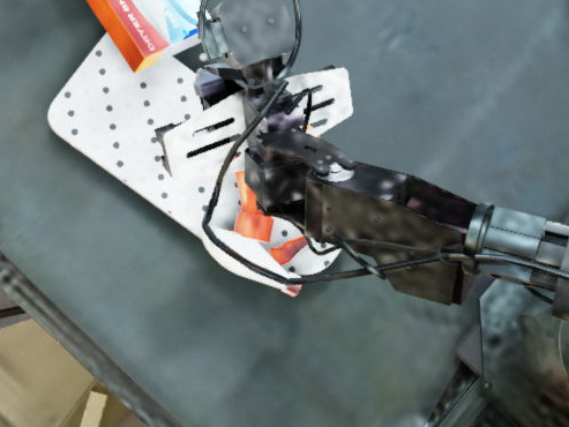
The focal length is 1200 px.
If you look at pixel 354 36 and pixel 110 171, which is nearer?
pixel 110 171

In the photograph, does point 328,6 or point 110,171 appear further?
point 328,6

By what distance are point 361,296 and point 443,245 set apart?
340 millimetres

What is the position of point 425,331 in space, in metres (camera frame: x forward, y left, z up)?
(1.104, -0.128, -0.107)

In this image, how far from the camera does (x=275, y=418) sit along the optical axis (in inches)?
41.88

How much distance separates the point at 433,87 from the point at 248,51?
13.75 inches

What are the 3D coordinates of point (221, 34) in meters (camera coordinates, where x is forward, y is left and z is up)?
(0.812, 0.043, 0.123)

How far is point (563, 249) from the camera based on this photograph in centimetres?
73.7

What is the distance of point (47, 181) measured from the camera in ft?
3.369

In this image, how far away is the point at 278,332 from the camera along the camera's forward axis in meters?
1.069

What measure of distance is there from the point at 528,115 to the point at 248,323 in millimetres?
336

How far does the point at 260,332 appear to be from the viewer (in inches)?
41.93

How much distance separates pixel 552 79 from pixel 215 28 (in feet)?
1.506

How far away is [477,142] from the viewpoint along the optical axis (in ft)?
3.703

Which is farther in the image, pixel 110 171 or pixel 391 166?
pixel 391 166

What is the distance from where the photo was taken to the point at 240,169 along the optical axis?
89.7cm

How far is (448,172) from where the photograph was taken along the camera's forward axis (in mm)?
1119

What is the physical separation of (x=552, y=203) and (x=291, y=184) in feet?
1.343

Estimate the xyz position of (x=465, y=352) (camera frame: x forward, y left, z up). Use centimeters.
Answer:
(108.6, -16.3, -12.4)

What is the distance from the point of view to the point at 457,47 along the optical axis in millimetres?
1130

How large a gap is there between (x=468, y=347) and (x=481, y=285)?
0.066 metres
